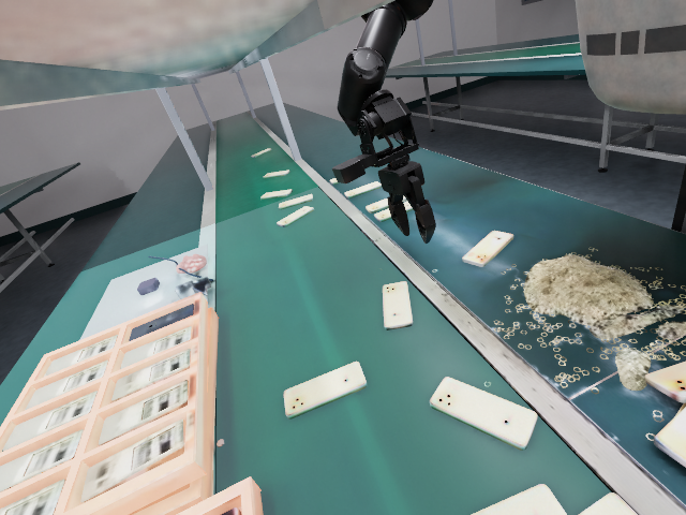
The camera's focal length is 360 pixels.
Operator: How far apart are the cream phone back cover at column 481, row 258 and the grey rail strip at column 610, row 472 in real space, point to point?
Robot: 407 mm
Operator: How much more depth does the orange compartment tray at column 71, row 495 have than the grey rail strip at column 610, row 472?
Robot: 96 mm
Operator: Camera-to-pixel column 127, row 483 range?
Robot: 427 mm
Operator: Say the depth of the cream phone back cover at column 481, row 258.
Robot: 688 mm
Operator: What's nearer the camera in this picture, pixel column 555, row 315 or pixel column 180, row 311?
Robot: Pixel column 555, row 315
